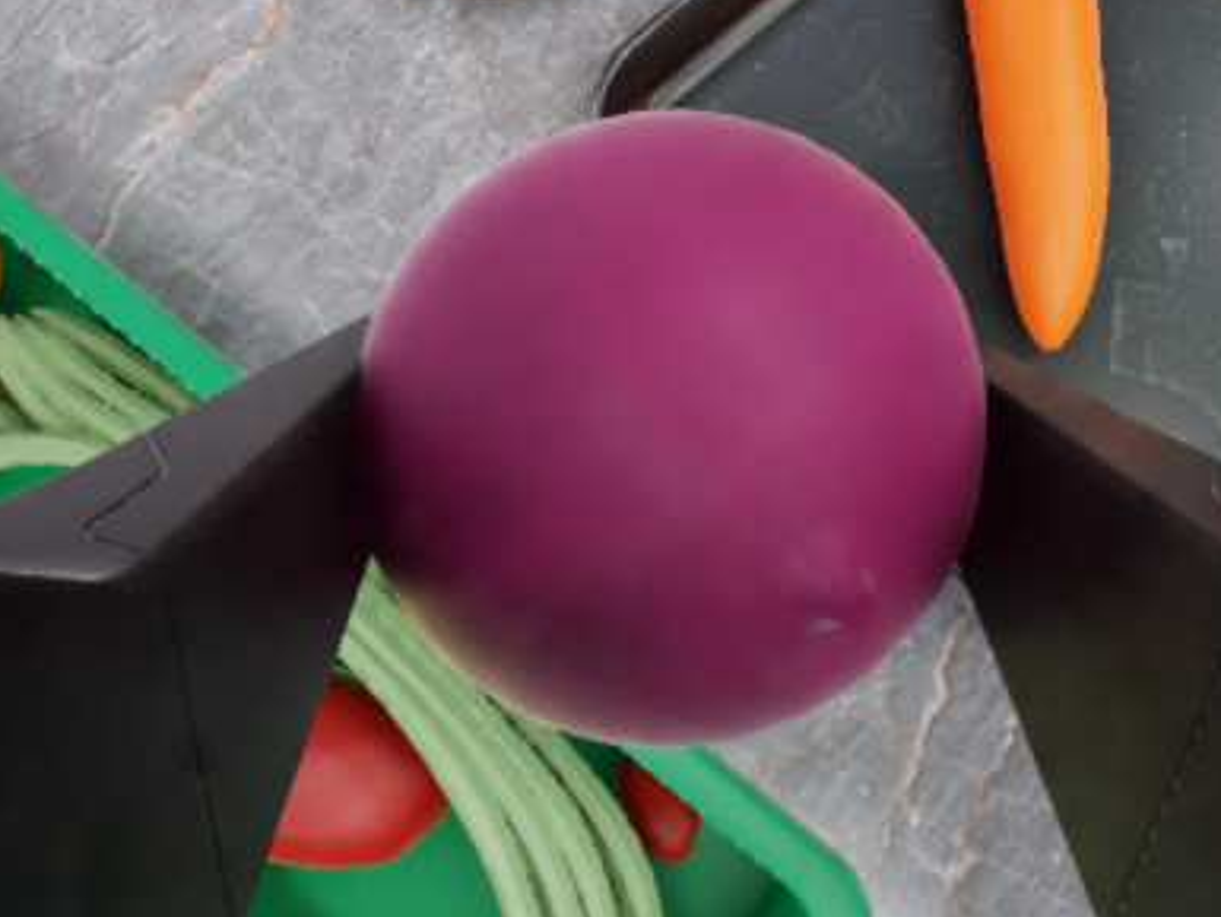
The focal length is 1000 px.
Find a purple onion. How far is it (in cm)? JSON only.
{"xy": [759, 395], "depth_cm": 7.5}
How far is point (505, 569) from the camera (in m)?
0.08
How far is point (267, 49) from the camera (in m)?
0.36
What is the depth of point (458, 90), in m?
0.35
